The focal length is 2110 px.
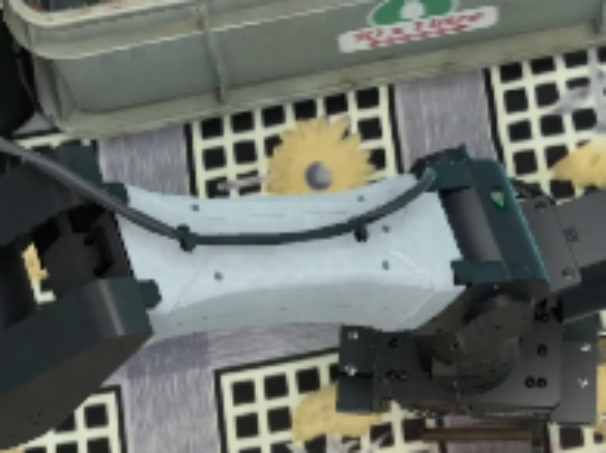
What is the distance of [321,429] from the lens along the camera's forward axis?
1285 mm

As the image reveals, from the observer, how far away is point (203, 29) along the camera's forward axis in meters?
1.242

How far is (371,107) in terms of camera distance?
1.351 meters

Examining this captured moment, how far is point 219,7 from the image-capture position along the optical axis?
123.7cm

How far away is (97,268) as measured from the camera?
0.895 meters

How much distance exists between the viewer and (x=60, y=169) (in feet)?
2.867

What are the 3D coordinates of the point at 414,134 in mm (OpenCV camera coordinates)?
(70, -57, 1342)

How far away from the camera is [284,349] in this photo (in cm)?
130.4

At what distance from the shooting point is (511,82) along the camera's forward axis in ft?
4.421

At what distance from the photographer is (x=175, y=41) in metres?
1.270
